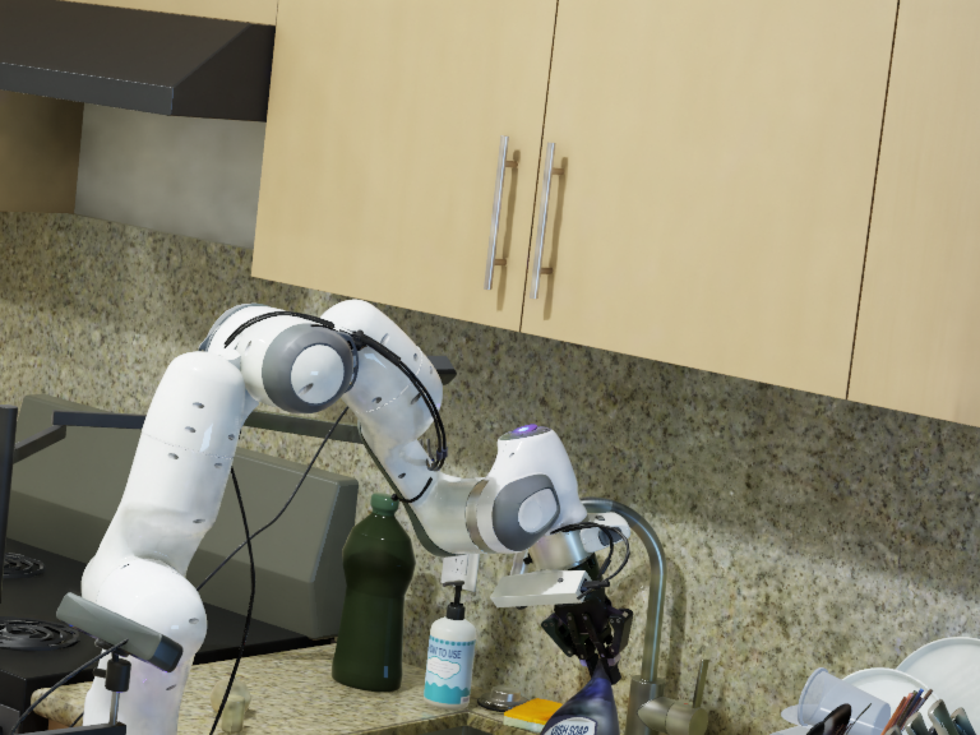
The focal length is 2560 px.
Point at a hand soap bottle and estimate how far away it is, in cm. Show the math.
Position in the image: (442, 660)
Opposite edges: (445, 709), (458, 579)
Apparent size = √((458 - 445)² + (709 - 579)²) = 131 px
Physical size ≈ 18.8 cm
Distance = focal length × physical size / apparent size = 2560 × 18.8 / 131 = 367.4 cm
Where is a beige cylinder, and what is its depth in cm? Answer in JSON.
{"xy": [229, 722], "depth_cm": 346.3}
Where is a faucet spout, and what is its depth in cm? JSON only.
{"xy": [657, 574], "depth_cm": 356.7}
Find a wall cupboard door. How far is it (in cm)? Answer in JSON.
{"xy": [766, 216], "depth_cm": 315.8}
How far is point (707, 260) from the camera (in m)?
3.22
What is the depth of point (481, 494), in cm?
318.6
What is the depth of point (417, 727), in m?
3.63
